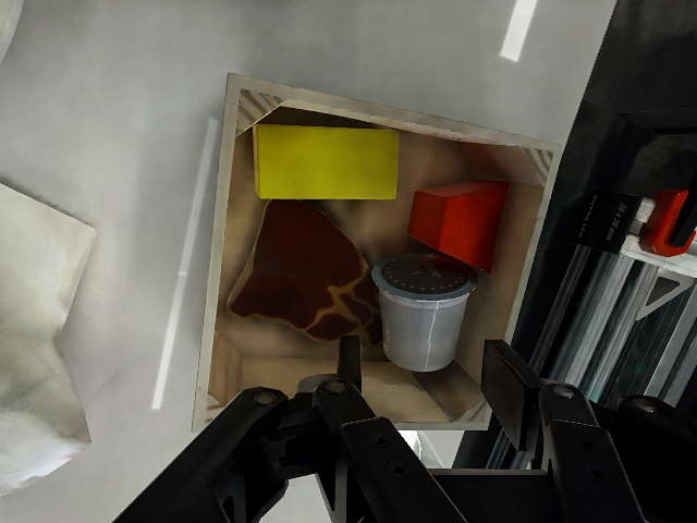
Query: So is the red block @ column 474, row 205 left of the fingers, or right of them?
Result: Right
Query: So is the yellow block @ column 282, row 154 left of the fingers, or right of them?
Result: Left
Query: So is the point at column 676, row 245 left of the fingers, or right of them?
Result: Right
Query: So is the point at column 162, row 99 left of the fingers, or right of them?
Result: Left
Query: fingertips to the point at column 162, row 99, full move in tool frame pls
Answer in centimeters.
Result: Left 10.9 cm, up 10.0 cm, forward 4.9 cm
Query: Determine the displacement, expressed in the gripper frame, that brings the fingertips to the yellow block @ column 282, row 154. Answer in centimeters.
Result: Left 5.4 cm, up 7.7 cm, forward 2.9 cm
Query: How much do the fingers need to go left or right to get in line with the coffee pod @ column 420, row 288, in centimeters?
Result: Right 0.5 cm
